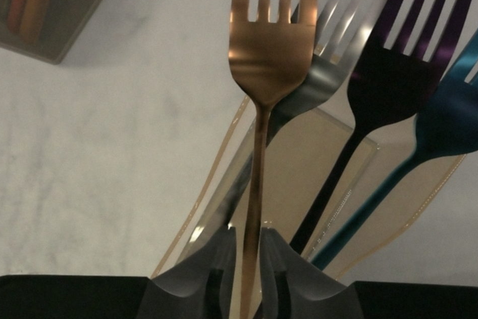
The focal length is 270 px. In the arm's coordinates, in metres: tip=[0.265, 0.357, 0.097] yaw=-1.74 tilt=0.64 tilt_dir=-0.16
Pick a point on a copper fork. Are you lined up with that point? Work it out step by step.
Copper fork: at (282, 49)
Where the gripper would land if lowered vertically: (249, 210)
Offset right in the image ≈ 0.010 m
Offset up in the image ≈ 0.072 m
Image right, in the arm's axes = (cos(yaw), sin(yaw)) = (cos(-1.74), sin(-1.74)) = (-0.168, -0.986)
Image up, in the arm's axes = (-sin(yaw), cos(yaw)) = (0.986, -0.168)
Move = offset right × image right + offset up × image up = 0.010 × (-0.168, -0.986) + 0.072 × (0.986, -0.168) = (0.069, -0.022) m
Goal = tip + move = (0.265, 0.357) + (0.069, -0.022) = (0.334, 0.335) m
Length of the move = √(0.069² + (-0.022)²) = 0.072 m
Lined up (within 0.02 m)? 0.072 ≥ 0.02, so no
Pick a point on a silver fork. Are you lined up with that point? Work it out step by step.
Silver fork: at (321, 91)
Where the gripper would land if lowered vertically: (249, 210)
Offset right in the image ≈ 0.024 m
Offset up in the image ≈ 0.061 m
Image right, in the arm's axes = (cos(yaw), sin(yaw)) = (cos(-1.74), sin(-1.74)) = (-0.168, -0.986)
Image up, in the arm's axes = (-sin(yaw), cos(yaw)) = (0.986, -0.168)
Move = offset right × image right + offset up × image up = 0.024 × (-0.168, -0.986) + 0.061 × (0.986, -0.168) = (0.056, -0.034) m
Goal = tip + move = (0.265, 0.357) + (0.056, -0.034) = (0.321, 0.323) m
Length of the move = √(0.056² + (-0.034)²) = 0.066 m
Lined up (within 0.02 m)? 0.066 ≥ 0.02, so no
